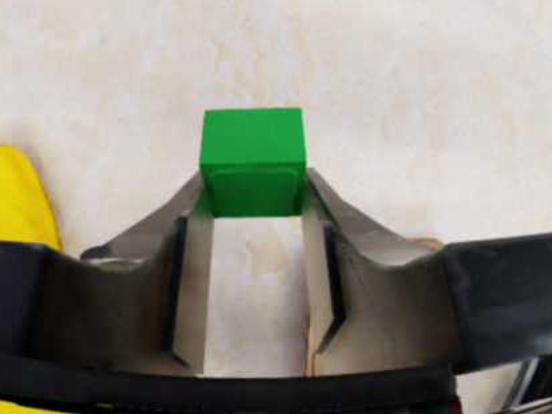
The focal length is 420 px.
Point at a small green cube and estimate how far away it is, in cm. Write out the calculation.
Location: (241, 155)
Edges: (198, 163), (306, 163)
Size in pixels = 306 - 198 = 108 px
Real size: about 3.2 cm
Depth = focal length * real size / size in pixels = 420 * 3.2 / 108 = 12.4 cm
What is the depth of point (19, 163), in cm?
27.8
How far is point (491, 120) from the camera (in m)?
0.275
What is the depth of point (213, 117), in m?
0.133
